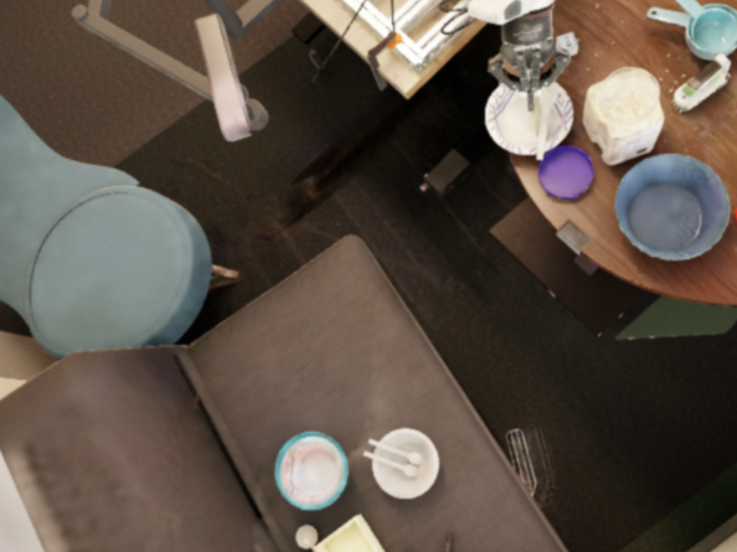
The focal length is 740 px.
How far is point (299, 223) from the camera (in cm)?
247.9
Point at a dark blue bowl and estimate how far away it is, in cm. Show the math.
Pixel: (694, 215)
Edges: (614, 207), (729, 207)
Size in the image = 729 - 614 = 115 px
Physical size ~ 17.4 cm
Depth = focal length * physical size / size in the image = 740 * 17.4 / 115 = 112.0 cm
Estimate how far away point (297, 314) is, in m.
2.002
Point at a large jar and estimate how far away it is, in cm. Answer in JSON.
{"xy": [624, 112], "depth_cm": 114.5}
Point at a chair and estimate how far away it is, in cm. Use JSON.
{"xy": [51, 217], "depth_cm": 212.1}
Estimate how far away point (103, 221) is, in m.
2.082
